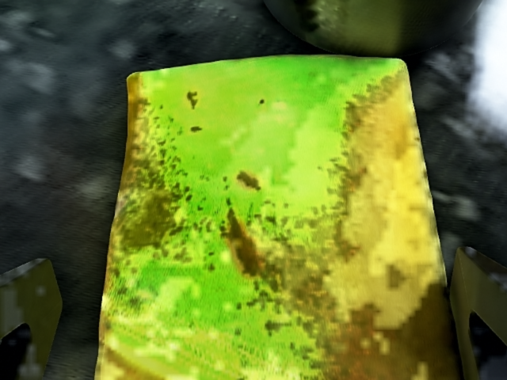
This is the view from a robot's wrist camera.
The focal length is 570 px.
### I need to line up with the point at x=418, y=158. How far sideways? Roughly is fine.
Right 4 cm.

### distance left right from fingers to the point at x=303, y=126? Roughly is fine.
Right 1 cm.

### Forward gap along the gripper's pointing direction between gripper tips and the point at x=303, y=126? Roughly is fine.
3 cm.

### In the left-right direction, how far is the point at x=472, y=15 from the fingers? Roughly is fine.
Right 6 cm.

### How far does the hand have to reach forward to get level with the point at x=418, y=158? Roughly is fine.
3 cm.

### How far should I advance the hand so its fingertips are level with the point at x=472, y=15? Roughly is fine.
8 cm.

